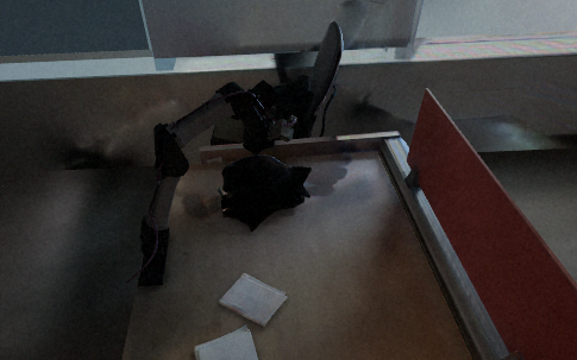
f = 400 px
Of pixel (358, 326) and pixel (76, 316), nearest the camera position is pixel (358, 326).
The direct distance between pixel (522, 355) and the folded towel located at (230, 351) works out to 698 millimeters.
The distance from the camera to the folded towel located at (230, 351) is 1054 millimeters.
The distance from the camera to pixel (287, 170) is 1457 millimeters.
